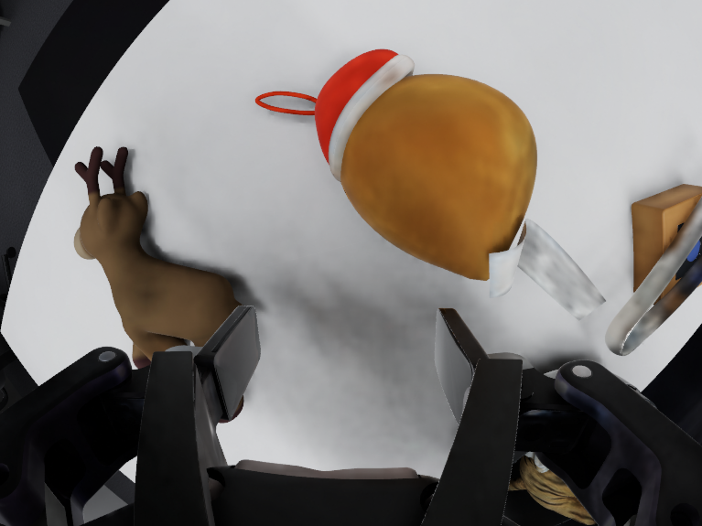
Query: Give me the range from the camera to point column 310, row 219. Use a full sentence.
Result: Relative to the camera, point column 310, row 219 sits at a depth of 23.0 cm.
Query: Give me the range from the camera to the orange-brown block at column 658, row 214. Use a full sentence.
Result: Relative to the camera, the orange-brown block at column 658, row 214 sits at a depth of 17.9 cm.
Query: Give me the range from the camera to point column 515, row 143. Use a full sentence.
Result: Relative to the camera, point column 515, row 143 sits at a depth of 13.6 cm.
